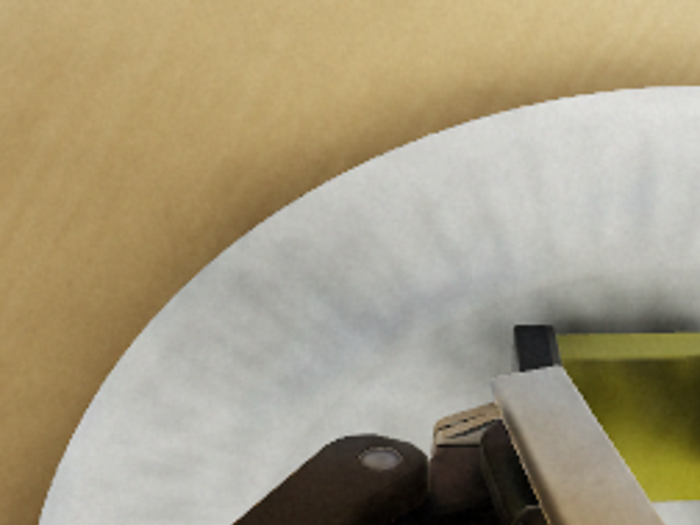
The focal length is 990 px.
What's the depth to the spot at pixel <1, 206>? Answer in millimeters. Approximately 183 mm.
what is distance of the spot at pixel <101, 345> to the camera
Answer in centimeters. Approximately 18.9 cm.
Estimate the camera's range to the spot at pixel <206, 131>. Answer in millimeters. Approximately 175 mm.
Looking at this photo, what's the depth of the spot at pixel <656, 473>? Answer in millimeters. Approximately 163 mm.
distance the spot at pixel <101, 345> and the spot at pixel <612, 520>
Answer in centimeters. Approximately 11.9 cm.
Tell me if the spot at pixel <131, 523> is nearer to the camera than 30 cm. Yes.
